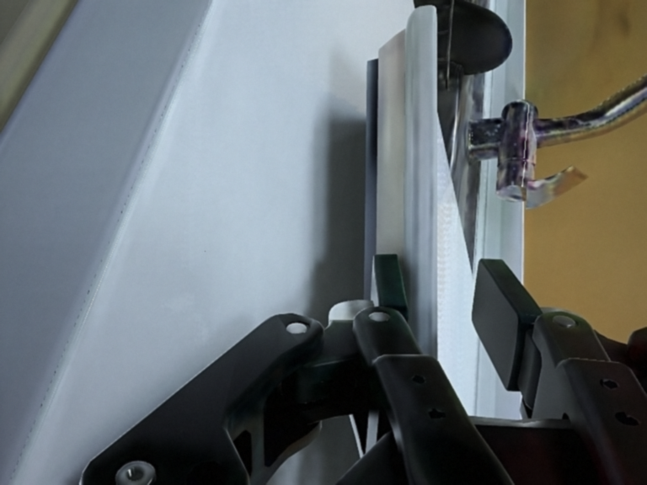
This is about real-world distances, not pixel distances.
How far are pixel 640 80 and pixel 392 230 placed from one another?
568 millimetres

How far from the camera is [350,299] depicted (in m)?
0.219

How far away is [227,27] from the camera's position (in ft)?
0.436

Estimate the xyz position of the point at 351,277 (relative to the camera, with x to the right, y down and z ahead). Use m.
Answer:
(0.011, 0.014, 0.221)

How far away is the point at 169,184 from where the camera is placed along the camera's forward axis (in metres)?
0.112

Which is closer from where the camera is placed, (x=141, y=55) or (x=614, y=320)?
(x=141, y=55)

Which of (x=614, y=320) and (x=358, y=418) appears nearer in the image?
(x=358, y=418)

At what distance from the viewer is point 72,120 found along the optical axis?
0.397ft

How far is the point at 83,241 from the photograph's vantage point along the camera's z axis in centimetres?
10.0

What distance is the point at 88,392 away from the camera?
0.092 m

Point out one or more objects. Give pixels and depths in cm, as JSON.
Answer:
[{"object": "tap lever", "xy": [535, 199], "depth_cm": 63.3}, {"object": "tap spout", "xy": [617, 106], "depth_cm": 62.6}, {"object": "faucet", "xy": [504, 141], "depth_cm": 67.2}]

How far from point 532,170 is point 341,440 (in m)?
0.528

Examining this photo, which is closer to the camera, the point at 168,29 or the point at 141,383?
the point at 141,383

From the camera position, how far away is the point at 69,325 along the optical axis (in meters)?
0.091

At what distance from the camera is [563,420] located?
98 mm

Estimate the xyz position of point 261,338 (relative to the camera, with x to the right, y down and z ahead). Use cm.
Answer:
(-1.3, 2.0, 11.4)
